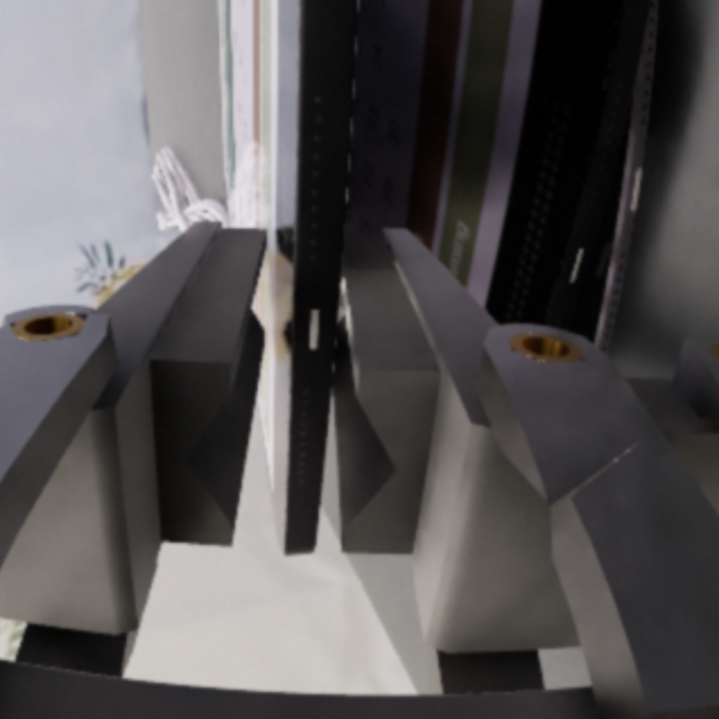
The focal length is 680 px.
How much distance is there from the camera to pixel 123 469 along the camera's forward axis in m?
0.051

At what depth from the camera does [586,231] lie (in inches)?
4.47

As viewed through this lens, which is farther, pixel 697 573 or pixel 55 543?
pixel 55 543

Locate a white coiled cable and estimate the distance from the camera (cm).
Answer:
[184,215], 40.8 cm

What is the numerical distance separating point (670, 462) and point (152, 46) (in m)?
0.499

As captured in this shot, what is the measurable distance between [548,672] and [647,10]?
159mm

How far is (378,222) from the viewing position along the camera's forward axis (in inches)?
6.97

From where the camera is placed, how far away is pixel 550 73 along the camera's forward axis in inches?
4.16

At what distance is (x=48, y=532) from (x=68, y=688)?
3.0cm

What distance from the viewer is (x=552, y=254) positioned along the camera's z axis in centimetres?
11.9

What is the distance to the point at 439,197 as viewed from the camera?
0.484 feet

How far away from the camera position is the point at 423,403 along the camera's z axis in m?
0.063

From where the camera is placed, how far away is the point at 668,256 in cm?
11.0

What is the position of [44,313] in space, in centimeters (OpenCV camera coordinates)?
(-2.6, -0.4, 5.2)

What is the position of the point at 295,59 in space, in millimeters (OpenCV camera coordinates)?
(-7, -34, 73)
